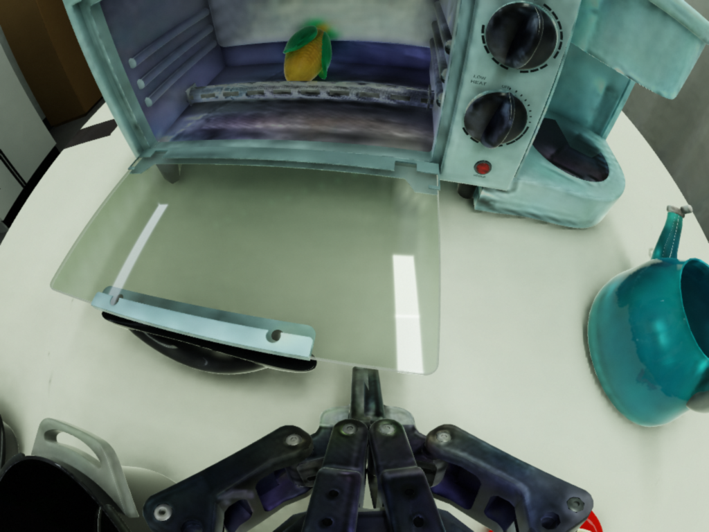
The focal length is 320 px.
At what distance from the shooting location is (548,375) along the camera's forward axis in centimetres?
17.3

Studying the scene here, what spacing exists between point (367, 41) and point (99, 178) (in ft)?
1.10

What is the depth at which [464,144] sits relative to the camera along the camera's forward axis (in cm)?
18.9

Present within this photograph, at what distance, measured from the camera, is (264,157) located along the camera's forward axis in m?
0.21

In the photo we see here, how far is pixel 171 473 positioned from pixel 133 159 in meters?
0.32

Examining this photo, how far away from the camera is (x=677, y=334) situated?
115mm

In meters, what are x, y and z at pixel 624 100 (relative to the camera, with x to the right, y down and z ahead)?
(0.255, -0.157, 0.202)

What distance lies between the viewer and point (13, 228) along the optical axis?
0.25m

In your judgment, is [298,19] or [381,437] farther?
[298,19]

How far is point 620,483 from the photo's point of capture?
126mm

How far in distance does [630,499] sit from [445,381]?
16.8 cm

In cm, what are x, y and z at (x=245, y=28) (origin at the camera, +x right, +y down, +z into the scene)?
(-11.7, -25.5, 27.0)

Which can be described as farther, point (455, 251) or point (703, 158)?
point (703, 158)

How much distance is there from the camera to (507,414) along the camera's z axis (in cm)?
16.2

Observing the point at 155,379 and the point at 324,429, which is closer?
the point at 324,429

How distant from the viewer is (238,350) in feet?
0.48

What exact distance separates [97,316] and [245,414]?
14.8 centimetres
